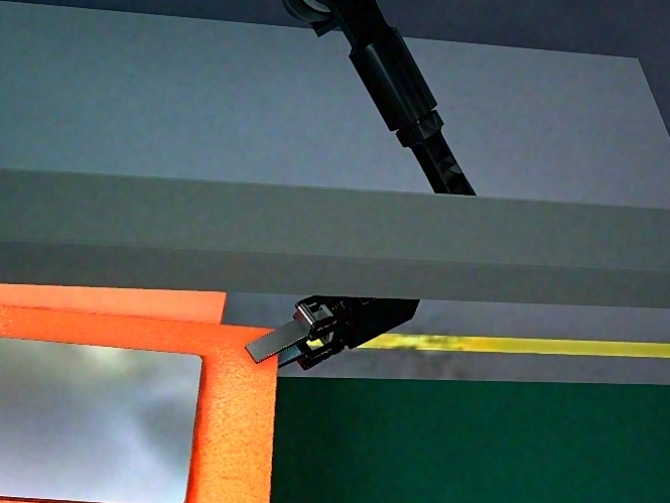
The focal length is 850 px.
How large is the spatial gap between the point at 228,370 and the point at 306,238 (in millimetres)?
548

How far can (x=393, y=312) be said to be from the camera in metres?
0.97

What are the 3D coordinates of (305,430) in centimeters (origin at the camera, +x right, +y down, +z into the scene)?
(-3.9, 23.9, 112.3)

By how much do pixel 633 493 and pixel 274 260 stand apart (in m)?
0.95

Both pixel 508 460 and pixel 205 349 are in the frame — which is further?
pixel 508 460

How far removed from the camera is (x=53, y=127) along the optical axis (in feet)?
8.00

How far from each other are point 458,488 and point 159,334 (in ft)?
1.52

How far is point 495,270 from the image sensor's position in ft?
1.19

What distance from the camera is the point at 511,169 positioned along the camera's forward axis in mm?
2606

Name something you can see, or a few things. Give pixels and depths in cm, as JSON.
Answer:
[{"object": "tablet computer", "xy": [85, 442], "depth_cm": 79.2}]

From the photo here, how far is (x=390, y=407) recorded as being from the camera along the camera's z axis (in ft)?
3.82

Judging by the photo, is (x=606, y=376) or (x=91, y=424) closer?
(x=91, y=424)

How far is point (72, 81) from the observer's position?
256.6cm

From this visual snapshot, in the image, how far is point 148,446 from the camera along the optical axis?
31.43 inches

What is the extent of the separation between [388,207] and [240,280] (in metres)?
0.07

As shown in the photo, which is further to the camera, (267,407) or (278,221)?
(267,407)

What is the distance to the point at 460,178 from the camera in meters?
1.08

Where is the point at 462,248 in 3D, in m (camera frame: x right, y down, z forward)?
(0.054, -0.001, 0.360)
